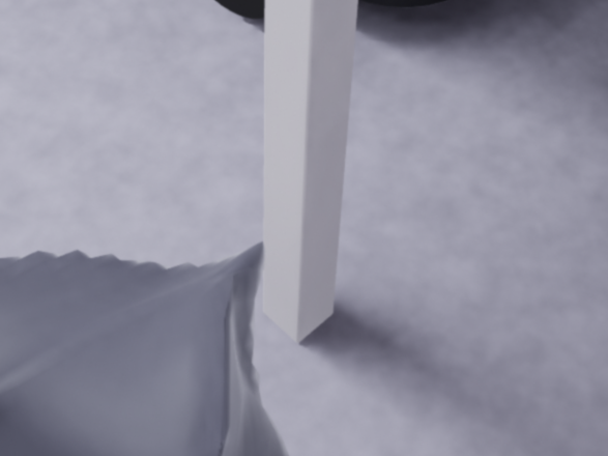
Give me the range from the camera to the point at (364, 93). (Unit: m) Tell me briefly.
Depth: 1.28 m.
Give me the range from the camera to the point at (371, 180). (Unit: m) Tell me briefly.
Depth: 1.23 m.
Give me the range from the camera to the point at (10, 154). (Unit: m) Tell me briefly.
Depth: 1.24 m.
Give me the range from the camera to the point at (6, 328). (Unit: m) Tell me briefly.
Depth: 0.37 m.
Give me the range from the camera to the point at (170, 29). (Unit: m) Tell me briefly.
Depth: 1.32 m.
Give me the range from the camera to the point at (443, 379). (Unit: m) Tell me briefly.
Depth: 1.13 m.
